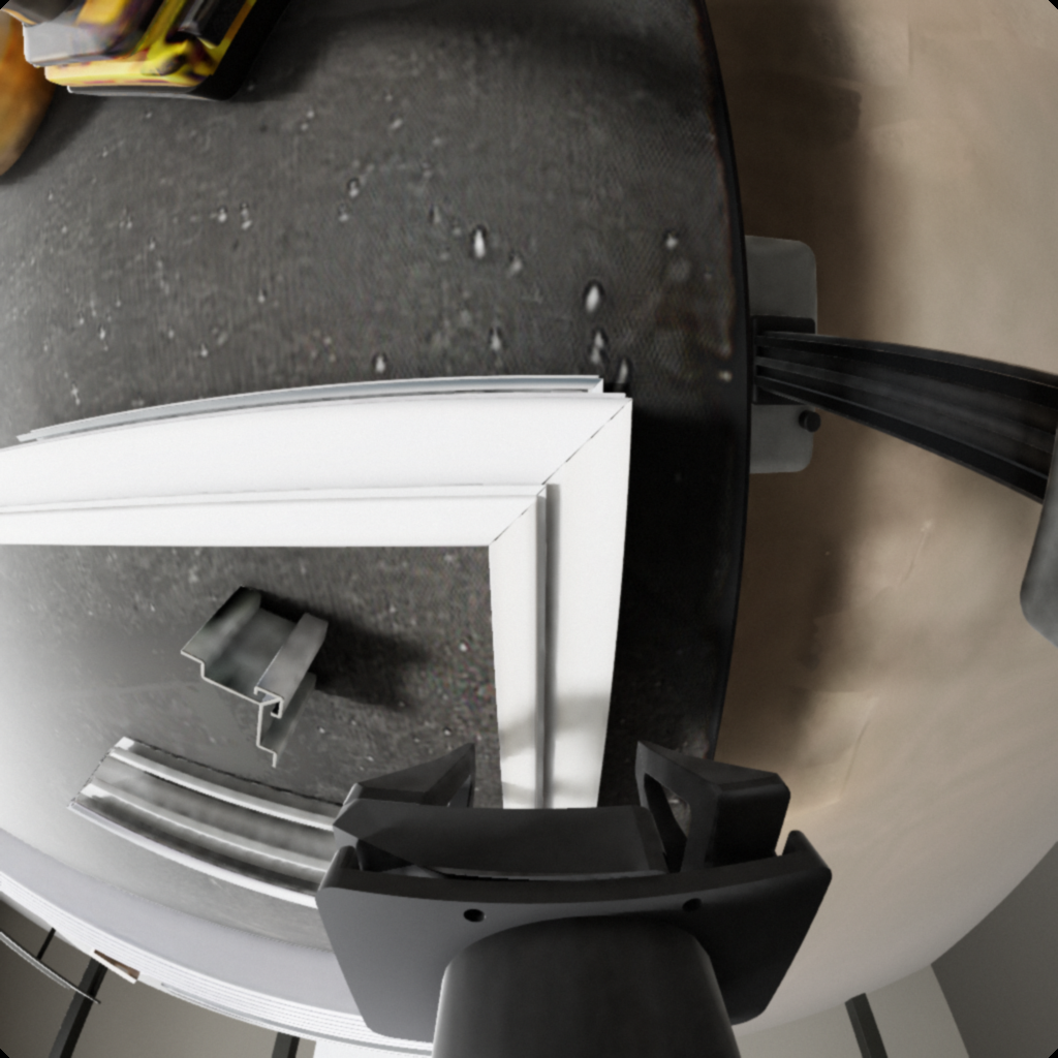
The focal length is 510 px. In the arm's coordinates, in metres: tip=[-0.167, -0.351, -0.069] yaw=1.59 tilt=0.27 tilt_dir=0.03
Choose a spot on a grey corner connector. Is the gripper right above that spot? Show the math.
Grey corner connector: at (278, 672)
Going straight down, the gripper lands at: (555, 741)
Error right in the image ≈ -0.113 m
Error up in the image ≈ 0.022 m
Image right, in the arm's axes = (cos(yaw), sin(yaw)) = (cos(1.59), sin(1.59)) = (-0.019, 1.000)
Image up, in the arm's axes = (-sin(yaw), cos(yaw)) = (-1.000, -0.019)
Move = error right × image right + error up × image up = -0.113 × (-0.019, 1.000) + 0.022 × (-1.000, -0.019) = (-0.020, -0.113) m
Target = tip + move = (-0.167, -0.351) + (-0.020, -0.113) = (-0.187, -0.464) m
Length of the move = √((-0.020)² + (-0.113)²) = 0.115 m
Lined up (within 0.02 m)? 0.115 ≥ 0.02, so no
